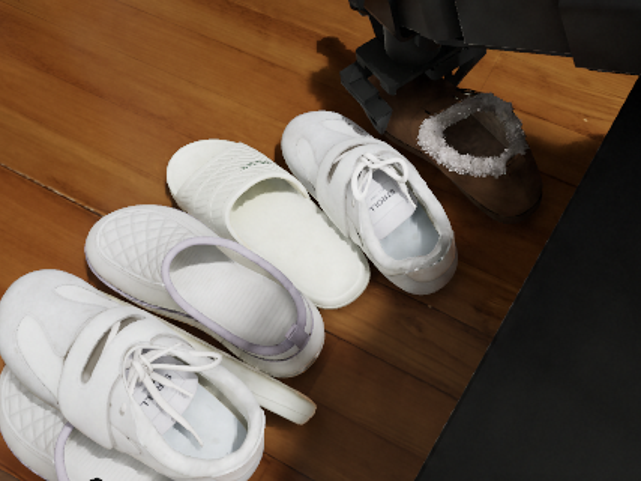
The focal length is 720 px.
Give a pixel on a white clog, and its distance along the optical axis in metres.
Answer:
(231,299), 0.711 metres

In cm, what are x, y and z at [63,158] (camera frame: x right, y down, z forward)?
(-30.4, -9.7, 85.8)

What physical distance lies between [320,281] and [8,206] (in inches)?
15.11

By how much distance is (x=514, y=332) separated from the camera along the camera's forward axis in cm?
46.2

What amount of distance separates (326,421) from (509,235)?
10.73 inches

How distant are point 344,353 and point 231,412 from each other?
0.15 m

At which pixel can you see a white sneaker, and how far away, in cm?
[179,388], 57.1 cm

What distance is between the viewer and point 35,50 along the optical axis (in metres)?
0.94

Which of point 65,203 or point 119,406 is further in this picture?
point 65,203

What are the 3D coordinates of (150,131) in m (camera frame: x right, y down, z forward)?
(-0.202, -0.130, 0.861)

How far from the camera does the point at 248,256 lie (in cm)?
69.5

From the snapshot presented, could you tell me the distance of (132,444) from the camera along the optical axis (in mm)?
548

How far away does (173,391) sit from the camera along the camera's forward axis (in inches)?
22.80

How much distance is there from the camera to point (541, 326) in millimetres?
461

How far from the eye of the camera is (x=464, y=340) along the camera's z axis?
0.71 metres

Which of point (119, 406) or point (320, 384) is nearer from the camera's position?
point (119, 406)

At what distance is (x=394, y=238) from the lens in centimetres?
74.6

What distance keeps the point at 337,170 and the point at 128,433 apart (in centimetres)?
31.1

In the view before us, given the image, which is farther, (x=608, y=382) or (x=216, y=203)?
(x=216, y=203)
